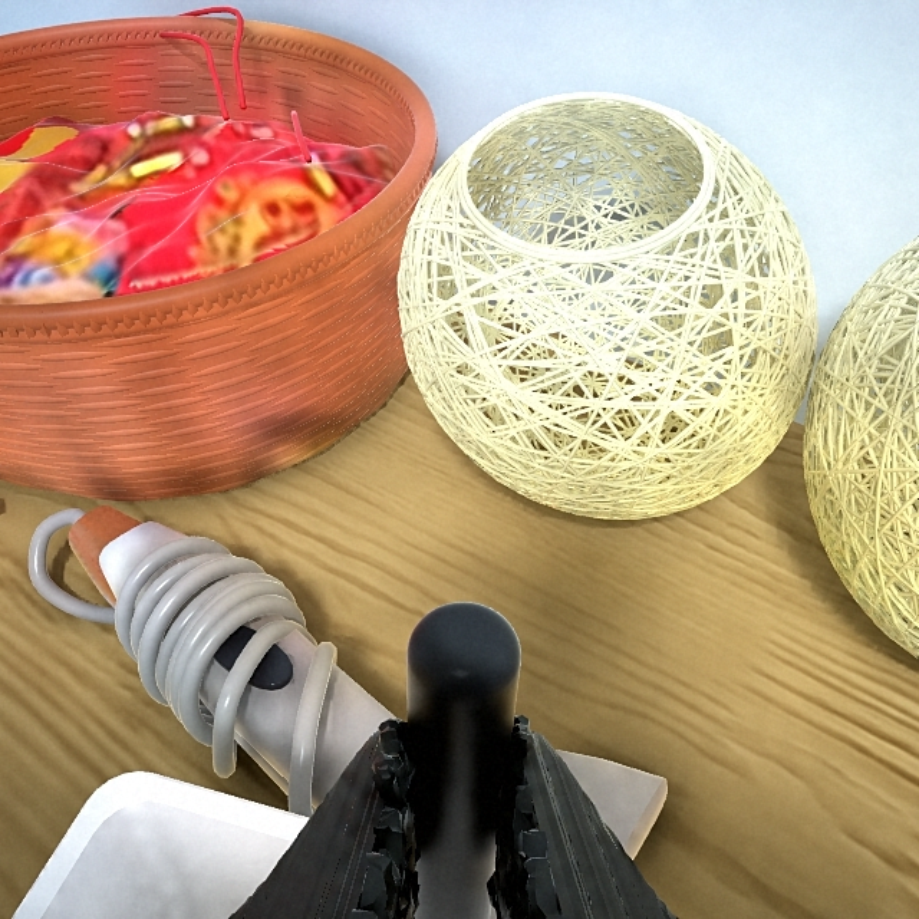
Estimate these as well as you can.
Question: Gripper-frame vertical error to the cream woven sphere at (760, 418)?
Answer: 35 millimetres down

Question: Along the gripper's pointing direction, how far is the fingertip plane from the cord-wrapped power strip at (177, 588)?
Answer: 135 millimetres

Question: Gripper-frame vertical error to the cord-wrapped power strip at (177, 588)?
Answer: 67 millimetres down

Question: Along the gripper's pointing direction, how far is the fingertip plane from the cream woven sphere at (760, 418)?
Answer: 176 millimetres

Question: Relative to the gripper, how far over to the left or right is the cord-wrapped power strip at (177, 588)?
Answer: 76 millimetres left

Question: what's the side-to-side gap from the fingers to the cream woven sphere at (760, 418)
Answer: 84 millimetres right

